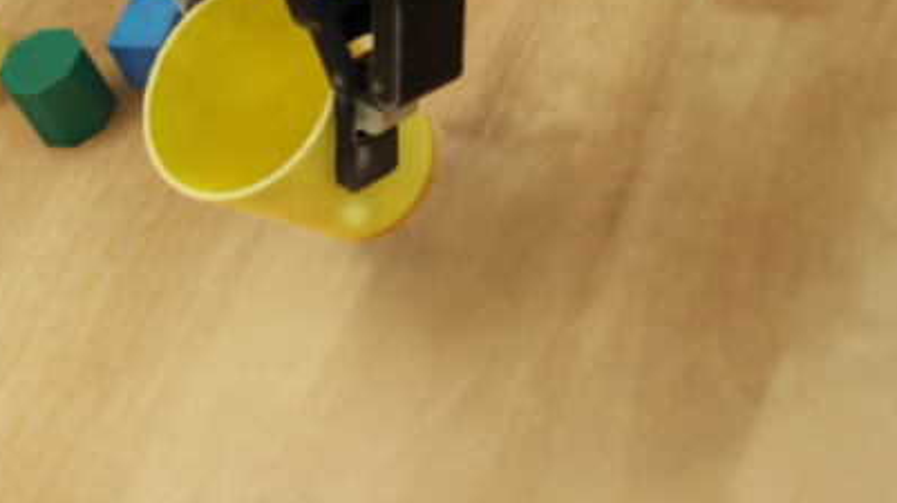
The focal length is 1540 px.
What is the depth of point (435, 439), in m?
0.518
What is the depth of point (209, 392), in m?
0.562
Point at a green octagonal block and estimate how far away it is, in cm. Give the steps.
Pixel: (81, 101)
Edge pixels: (24, 38), (91, 138)
Apparent size = sqrt((91 - 24)^2 + (138 - 38)^2) = 120 px
Physical size ≈ 5.2 cm
Depth = focal length * physical size / apparent size = 1540 * 5.2 / 120 = 66.7 cm
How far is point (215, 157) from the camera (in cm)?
53.3
